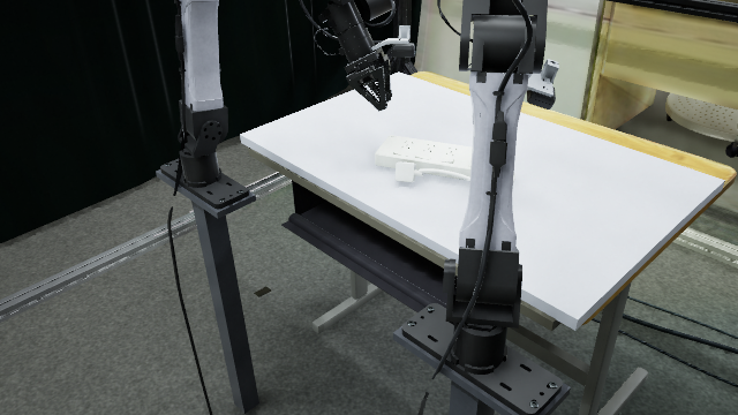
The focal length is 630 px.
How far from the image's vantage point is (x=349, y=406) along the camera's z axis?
1.47 meters

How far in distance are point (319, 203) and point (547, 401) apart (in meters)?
0.77

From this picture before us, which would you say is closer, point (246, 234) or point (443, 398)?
point (443, 398)

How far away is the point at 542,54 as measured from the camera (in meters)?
0.67

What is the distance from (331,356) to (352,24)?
857mm

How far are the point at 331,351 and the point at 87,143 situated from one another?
1128mm

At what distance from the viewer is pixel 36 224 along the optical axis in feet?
6.83

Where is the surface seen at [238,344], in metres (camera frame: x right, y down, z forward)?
(-0.281, 0.293, 1.343)

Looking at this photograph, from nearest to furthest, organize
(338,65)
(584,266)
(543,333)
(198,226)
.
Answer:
1. (584,266)
2. (198,226)
3. (543,333)
4. (338,65)

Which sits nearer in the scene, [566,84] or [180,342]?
[180,342]

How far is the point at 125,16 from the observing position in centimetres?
207.0

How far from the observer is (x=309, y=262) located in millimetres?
1937

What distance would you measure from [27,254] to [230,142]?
0.92 meters

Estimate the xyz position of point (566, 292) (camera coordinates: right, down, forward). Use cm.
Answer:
(27.8, 11.9, 88.2)

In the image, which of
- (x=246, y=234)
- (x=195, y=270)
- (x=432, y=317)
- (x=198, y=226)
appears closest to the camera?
(x=432, y=317)

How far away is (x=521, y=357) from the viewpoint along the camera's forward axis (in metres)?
0.76

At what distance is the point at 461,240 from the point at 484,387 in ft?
0.58

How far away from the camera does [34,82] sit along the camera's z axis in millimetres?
1934

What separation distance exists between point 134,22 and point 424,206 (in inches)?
57.79

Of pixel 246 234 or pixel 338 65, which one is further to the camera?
pixel 338 65

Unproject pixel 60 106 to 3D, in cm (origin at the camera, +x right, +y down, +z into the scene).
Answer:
(-98.5, -32.2, 200.0)

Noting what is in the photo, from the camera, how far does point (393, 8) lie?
1.15 m

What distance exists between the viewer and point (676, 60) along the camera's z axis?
2.15 meters
